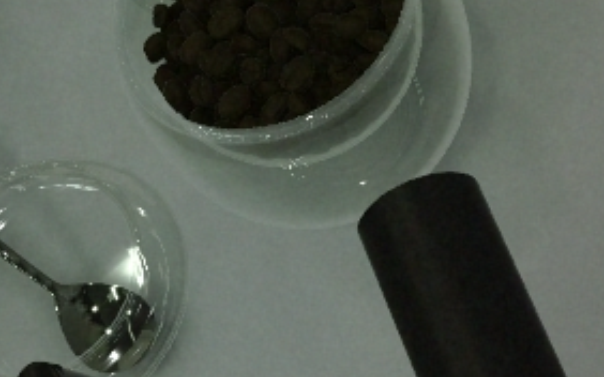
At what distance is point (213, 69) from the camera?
0.427m

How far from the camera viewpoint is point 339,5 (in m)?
0.428

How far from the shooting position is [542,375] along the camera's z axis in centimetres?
14.3

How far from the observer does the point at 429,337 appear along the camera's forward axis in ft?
0.481

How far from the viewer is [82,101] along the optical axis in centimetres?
52.8

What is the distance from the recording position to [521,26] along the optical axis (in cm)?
49.1

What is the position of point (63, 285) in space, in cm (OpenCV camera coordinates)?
(-7.4, 3.0, 48.3)

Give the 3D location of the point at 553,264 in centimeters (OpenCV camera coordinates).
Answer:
(7.3, 2.2, 45.8)

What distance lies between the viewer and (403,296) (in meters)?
0.150

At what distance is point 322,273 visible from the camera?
1.566 feet
